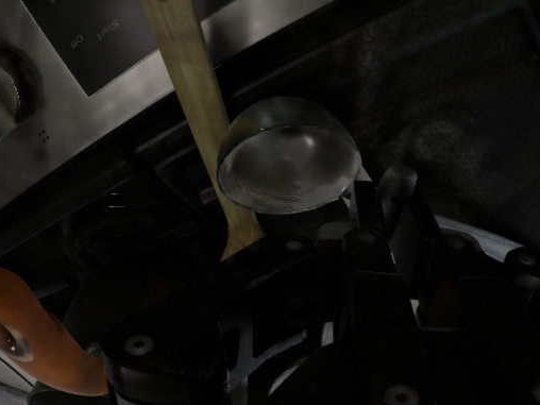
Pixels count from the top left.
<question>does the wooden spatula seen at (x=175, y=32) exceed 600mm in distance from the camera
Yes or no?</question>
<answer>No</answer>
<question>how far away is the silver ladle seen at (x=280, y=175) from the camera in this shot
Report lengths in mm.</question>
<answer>280</answer>
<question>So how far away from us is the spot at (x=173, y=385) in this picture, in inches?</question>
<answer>3.2</answer>
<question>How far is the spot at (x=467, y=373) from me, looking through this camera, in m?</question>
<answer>0.088</answer>
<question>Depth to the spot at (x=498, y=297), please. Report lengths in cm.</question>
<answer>9.9</answer>
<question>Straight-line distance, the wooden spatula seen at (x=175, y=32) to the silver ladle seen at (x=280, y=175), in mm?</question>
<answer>96</answer>
